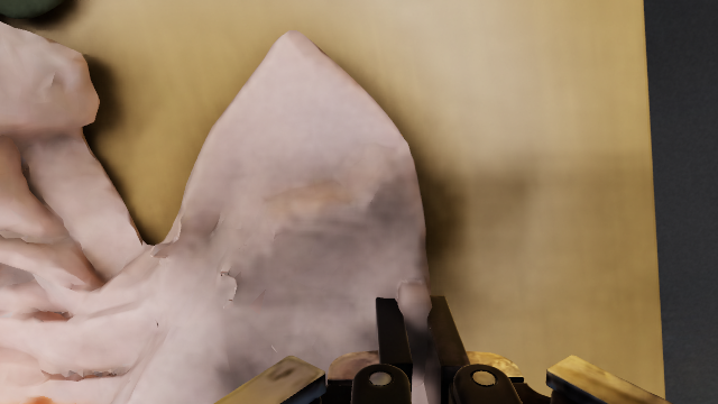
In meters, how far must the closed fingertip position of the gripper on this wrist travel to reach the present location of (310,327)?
0.030

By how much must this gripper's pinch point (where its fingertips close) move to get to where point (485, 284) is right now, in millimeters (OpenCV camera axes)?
(26, -10, 13)

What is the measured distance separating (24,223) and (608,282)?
0.174 metres

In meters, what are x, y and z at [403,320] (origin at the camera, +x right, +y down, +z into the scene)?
(0.012, 0.031, 0.132)

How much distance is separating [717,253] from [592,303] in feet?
3.268

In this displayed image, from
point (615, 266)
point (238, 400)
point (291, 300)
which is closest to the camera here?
point (238, 400)

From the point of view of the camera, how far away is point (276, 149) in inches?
5.48

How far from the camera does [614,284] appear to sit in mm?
161

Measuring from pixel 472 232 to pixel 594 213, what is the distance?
37mm

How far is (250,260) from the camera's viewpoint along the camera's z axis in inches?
5.05

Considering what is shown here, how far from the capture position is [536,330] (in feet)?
0.545

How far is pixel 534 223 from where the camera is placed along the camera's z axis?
0.156m

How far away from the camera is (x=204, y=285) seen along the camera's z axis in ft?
0.426

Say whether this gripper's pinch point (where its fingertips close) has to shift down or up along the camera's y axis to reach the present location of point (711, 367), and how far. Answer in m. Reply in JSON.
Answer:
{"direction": "down", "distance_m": 0.300}

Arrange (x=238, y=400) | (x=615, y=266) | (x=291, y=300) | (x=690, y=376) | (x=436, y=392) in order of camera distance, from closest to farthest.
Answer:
(x=238, y=400) < (x=436, y=392) < (x=291, y=300) < (x=615, y=266) < (x=690, y=376)

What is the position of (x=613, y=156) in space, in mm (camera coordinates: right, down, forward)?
(76, -14, 150)

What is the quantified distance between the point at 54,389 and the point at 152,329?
37mm

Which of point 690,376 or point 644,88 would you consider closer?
point 644,88

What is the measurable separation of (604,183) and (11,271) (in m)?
0.178

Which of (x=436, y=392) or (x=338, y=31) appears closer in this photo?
(x=436, y=392)

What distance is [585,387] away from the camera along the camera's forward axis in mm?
94

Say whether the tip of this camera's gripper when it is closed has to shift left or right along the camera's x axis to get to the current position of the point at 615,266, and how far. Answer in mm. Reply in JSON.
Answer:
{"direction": "right", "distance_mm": 67}

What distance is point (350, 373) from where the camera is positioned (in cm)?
11.5

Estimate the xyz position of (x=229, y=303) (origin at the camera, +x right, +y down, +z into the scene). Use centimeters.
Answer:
(-3.3, 2.6, 12.8)

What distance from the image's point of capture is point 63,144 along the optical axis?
14.3 cm

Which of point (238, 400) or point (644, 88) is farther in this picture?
point (644, 88)

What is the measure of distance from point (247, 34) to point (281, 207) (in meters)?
0.052
